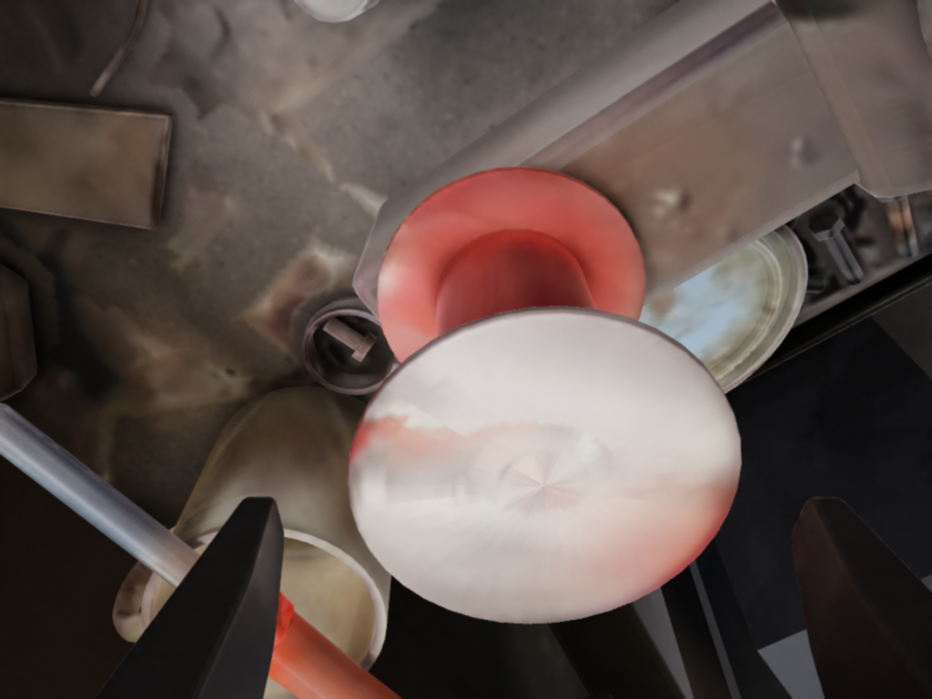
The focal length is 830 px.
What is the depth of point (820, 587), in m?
0.11
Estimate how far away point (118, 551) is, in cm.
46.6
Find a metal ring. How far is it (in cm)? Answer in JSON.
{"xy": [309, 355], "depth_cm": 29.7}
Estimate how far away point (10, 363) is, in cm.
29.4
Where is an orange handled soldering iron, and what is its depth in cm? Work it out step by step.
Position in the image: (64, 481)
Opposite edges: (75, 511), (101, 478)
Size in pixels = sqrt((101 - 75)**2 + (511 - 478)**2) = 42 px
Physical size ~ 1.1 cm
Distance = focal length * physical size / size in pixels = 830 * 1.1 / 42 = 21.7 cm
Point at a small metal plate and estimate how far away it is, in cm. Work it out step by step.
Position in the image: (90, 146)
Opposite edges: (76, 218), (86, 104)
Size in pixels = sqrt((86 - 76)**2 + (218 - 104)**2) = 114 px
Physical size ~ 3.8 cm
Distance = focal length * physical size / size in pixels = 830 * 3.8 / 114 = 27.7 cm
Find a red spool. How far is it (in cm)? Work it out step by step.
Position in the image: (543, 358)
Opposite edges: (349, 500), (655, 327)
Size in pixels = sqrt((655 - 349)**2 + (500 - 327)**2) = 352 px
Physical size ~ 4.9 cm
Distance = focal length * physical size / size in pixels = 830 * 4.9 / 352 = 11.6 cm
